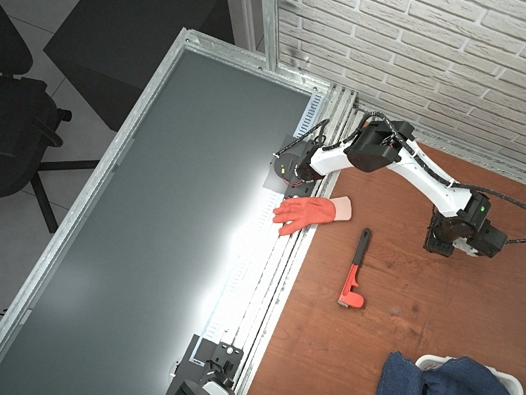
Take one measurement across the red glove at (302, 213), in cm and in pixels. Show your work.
True span ≈ 23.5 cm
Opposite edges: (272, 220), (352, 202)
Apparent span = √((352 − 272)² + (220 − 202)²) = 82 px
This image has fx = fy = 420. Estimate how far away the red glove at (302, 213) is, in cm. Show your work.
Distance from the camera = focal length × true span / apparent span = 420 × 23.5 / 82 = 120.4 cm
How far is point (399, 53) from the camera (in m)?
1.088
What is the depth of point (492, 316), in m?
1.141
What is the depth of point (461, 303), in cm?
114.5
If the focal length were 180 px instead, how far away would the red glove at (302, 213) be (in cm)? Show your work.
Distance from the camera = focal length × true span / apparent span = 180 × 23.5 / 82 = 51.6 cm
